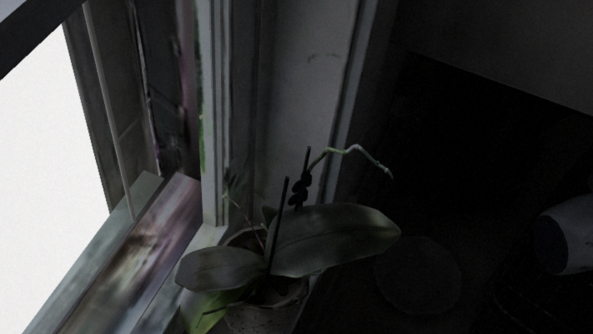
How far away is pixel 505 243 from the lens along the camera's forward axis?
1.070 metres

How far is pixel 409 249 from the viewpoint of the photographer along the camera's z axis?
1028mm

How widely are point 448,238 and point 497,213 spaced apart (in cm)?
10.8

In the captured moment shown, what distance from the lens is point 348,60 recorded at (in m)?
0.505

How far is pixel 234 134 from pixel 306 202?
138 millimetres

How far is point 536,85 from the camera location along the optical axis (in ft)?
1.981

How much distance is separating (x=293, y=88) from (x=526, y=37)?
212 mm

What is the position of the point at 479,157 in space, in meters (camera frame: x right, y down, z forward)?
(0.281, -0.015, 0.992)

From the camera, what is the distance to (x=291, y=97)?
56.2 cm

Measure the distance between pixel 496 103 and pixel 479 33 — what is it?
13.22 inches

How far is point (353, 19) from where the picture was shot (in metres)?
0.473

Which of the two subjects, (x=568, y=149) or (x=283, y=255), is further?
(x=568, y=149)

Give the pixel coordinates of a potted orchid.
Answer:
(277, 256)

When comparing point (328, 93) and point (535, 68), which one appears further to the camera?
point (535, 68)

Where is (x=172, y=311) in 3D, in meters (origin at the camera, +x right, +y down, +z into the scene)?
(-0.116, 0.135, 0.609)

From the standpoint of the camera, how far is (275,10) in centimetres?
49.7

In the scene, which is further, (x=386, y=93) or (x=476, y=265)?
(x=476, y=265)

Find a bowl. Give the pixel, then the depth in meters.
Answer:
(426,288), 1.000 meters

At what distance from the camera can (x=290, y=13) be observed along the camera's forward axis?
494mm
